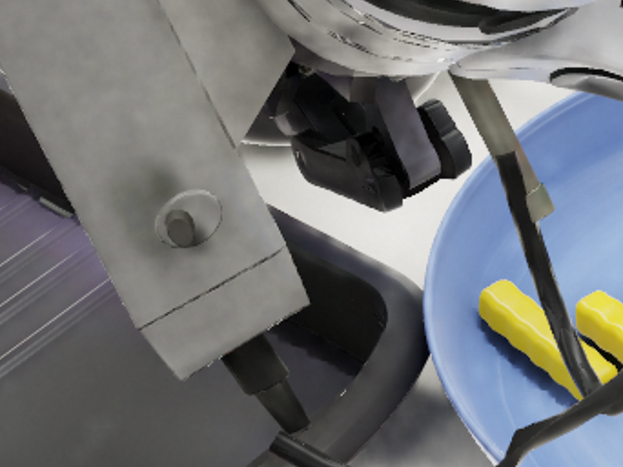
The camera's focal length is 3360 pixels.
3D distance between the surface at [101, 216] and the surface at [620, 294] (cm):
31.2
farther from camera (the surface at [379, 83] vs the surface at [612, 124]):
surface at [612, 124]
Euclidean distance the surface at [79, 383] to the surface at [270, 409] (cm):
26.9
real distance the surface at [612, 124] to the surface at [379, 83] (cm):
23.9
